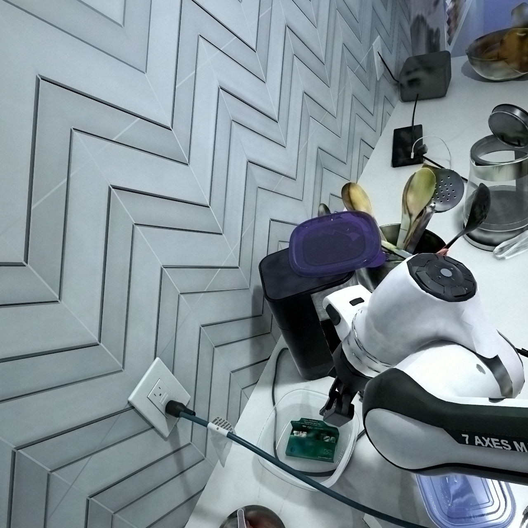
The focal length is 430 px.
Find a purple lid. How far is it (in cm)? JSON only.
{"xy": [340, 253], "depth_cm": 77.5}
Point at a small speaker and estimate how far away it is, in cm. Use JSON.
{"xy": [419, 69], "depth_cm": 156.8}
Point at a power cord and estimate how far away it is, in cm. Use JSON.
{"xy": [175, 407], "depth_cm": 66.9}
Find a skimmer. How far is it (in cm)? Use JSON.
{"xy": [432, 208], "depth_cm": 87.3}
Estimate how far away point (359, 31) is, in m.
1.281
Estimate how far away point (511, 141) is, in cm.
89.6
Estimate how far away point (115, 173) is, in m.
0.570
